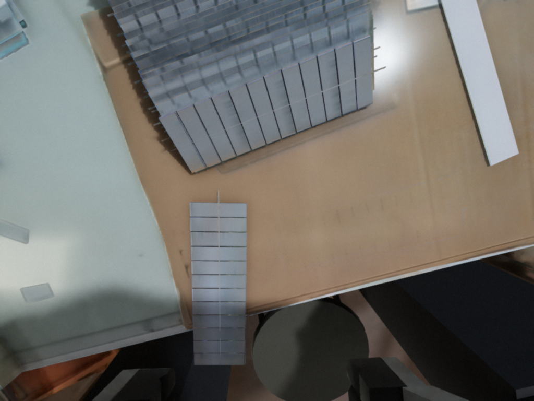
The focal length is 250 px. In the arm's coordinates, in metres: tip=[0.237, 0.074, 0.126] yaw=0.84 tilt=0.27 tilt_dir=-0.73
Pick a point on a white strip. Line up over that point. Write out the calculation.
White strip: pixel (483, 94)
Where the gripper would land: (261, 257)
Gap right in the picture: about 0.152 m
Gap up in the picture: about 0.109 m
Picture right, in the arm's axes = (cos(yaw), sin(yaw)) = (cos(0.84), sin(0.84)) = (0.667, 0.745)
Picture up, in the arm's axes = (-sin(yaw), cos(yaw)) = (-0.745, 0.667)
Move = gap right * picture right + gap up * picture up = 0.152 * (0.667, 0.745) + 0.109 * (-0.745, 0.667) = (0.020, 0.186) m
Goal = tip + move = (0.237, 0.074) + (0.020, 0.186) = (0.257, 0.260) m
Length of the move = sqrt(0.020^2 + 0.186^2) = 0.187 m
Already lined up (within 0.02 m)? 0.187 >= 0.02, so no
